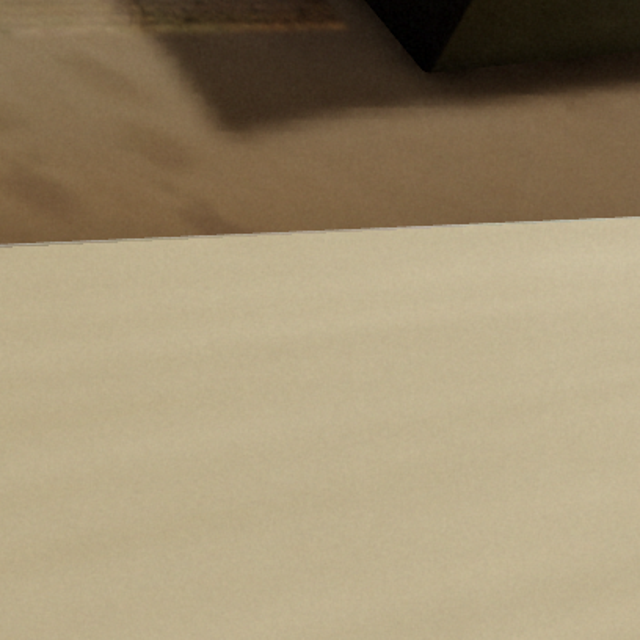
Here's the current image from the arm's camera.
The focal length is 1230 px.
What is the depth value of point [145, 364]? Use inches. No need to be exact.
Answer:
5 inches
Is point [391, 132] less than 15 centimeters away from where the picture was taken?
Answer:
No
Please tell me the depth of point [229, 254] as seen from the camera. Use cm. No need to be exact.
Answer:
15 centimeters
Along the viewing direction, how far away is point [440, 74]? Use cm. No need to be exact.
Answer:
28 centimeters
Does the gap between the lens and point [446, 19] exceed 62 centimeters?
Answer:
No
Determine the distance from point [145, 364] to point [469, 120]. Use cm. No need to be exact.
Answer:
15 centimeters
